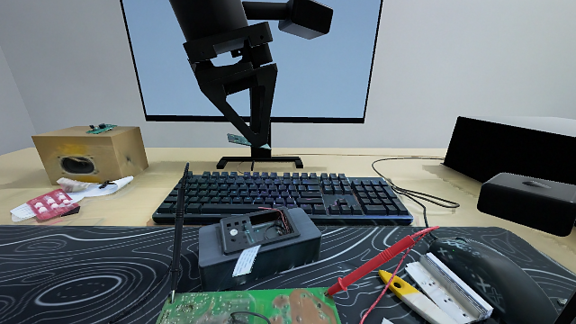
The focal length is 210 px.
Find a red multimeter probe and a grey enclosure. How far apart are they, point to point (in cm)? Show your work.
Red multimeter probe: at (404, 244), depth ≈ 17.1 cm
Grey enclosure: at (289, 245), depth ≈ 25.5 cm
Difference across the image ≈ 10.0 cm
Depth difference = 25.5 − 17.1 = 8.4 cm
Total distance = √(difference across the image² + depth difference²) = √(10.0² + 8.4²) = 13.1 cm
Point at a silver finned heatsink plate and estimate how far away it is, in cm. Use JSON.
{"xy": [437, 292], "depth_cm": 24.1}
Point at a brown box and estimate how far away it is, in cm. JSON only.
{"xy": [68, 151], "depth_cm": 44.1}
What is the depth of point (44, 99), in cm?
114.8
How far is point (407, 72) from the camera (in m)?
1.237
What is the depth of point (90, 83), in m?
1.136
